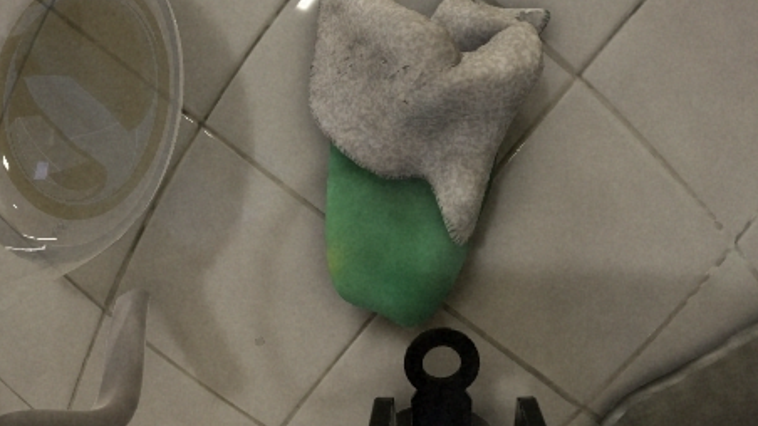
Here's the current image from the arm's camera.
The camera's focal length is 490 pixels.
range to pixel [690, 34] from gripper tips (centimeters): 18.7
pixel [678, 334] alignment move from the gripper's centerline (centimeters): 11.6 right, 0.3 up
